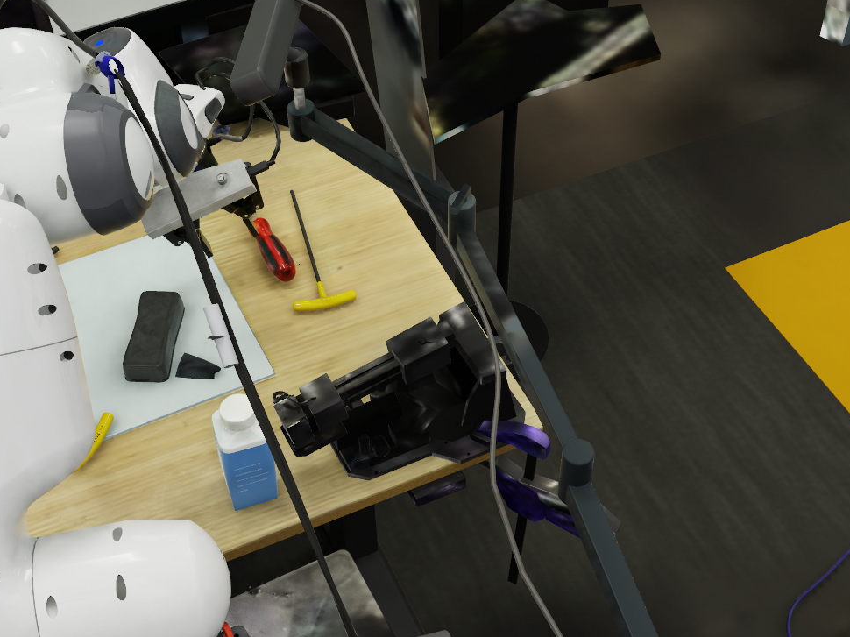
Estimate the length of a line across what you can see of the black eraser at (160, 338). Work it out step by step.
Physical size ≈ 5.5 cm
Opposite edges: (132, 332), (176, 342)
Apparent size = √((176 - 132)² + (342 - 332)²) = 45 px
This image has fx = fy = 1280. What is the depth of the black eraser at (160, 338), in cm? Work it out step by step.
Distance = focal length × physical size / apparent size = 1280 × 5.5 / 45 = 156.4 cm
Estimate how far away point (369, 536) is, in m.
2.181
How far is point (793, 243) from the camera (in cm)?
277.3
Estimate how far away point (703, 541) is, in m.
2.282
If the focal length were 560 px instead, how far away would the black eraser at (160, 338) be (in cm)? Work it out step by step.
Distance = focal length × physical size / apparent size = 560 × 5.5 / 45 = 68.4 cm
